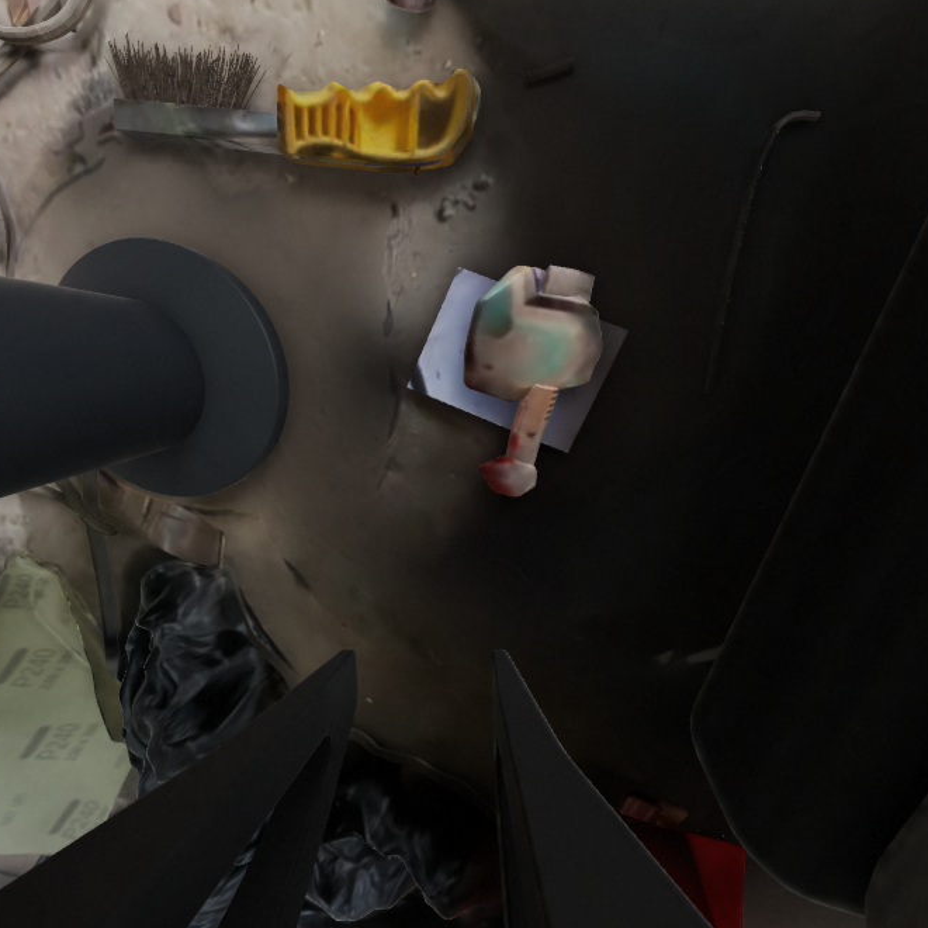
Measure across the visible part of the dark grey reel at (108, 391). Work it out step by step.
Real size ≈ 13.9 cm
Edge pixels: (98, 246), (115, 473)
Size in pixels = √((115 - 98)² + (473 - 246)²) = 228 px
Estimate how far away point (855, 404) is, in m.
0.126
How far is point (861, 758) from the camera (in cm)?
10.9
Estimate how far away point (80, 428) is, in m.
0.141
